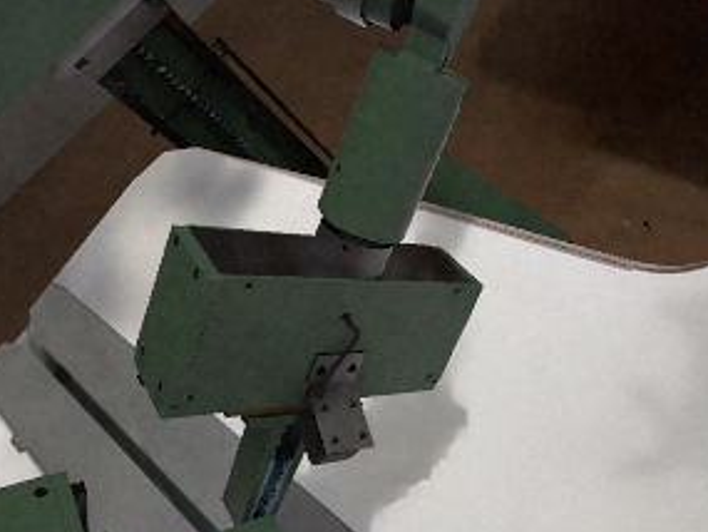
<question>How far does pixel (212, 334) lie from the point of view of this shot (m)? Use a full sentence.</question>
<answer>Judging by eye, pixel (212, 334) is 0.298 m from the camera.</answer>
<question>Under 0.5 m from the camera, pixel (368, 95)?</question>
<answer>yes</answer>
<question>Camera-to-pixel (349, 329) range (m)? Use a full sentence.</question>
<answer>The z-distance from the camera to pixel (349, 329) is 0.336 m.</answer>
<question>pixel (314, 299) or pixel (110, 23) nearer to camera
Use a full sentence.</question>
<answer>Comparing pixel (314, 299) and pixel (110, 23), the smaller distance from the camera belongs to pixel (314, 299).</answer>
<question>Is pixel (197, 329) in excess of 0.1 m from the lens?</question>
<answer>yes</answer>
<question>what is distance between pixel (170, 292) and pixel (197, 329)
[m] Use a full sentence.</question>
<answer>Pixel (197, 329) lies at a distance from pixel (170, 292) of about 0.025 m.</answer>
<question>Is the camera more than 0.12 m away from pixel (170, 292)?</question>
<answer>yes</answer>
